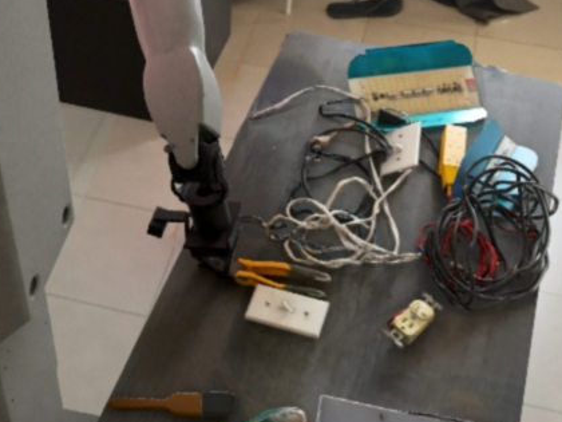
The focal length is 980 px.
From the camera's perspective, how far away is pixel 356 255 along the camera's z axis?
62.26 inches

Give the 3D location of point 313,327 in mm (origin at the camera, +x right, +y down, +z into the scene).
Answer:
(48, 173, 1468)

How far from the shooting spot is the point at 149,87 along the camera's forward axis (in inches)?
55.39

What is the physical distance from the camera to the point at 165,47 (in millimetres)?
1413

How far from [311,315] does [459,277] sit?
9.50 inches

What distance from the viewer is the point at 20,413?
1362mm

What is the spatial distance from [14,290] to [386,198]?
766 millimetres

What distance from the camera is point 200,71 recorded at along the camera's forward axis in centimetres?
139.5

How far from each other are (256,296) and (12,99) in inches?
24.65

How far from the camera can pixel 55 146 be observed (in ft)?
3.73

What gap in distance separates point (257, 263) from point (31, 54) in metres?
0.64

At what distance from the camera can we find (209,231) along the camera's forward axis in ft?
4.82

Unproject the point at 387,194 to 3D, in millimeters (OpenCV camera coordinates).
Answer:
(179, -27, 1682)

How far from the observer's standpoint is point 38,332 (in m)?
1.38
